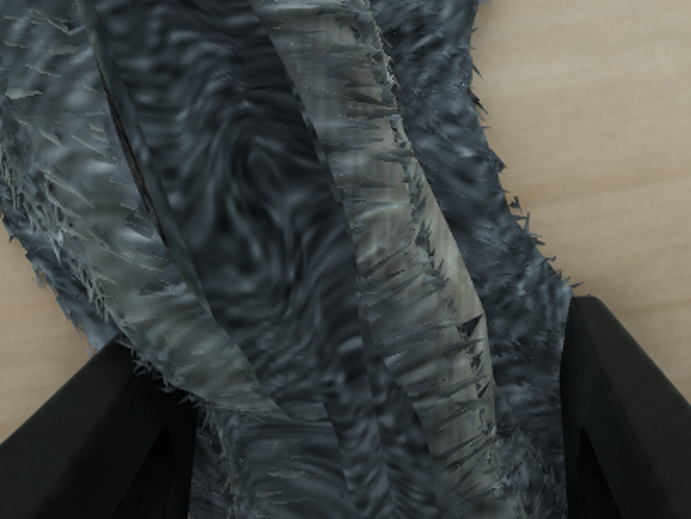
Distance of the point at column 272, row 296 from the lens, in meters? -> Around 0.109 meters.
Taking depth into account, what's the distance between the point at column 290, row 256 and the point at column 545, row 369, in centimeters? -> The distance is about 3.4 centimeters.
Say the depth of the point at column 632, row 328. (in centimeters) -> Approximately 12.2 centimeters.
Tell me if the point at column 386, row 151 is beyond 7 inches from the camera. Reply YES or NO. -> NO
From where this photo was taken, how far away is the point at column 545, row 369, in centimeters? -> Roughly 11.7 centimeters.
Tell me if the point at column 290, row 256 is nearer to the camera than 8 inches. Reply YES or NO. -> YES
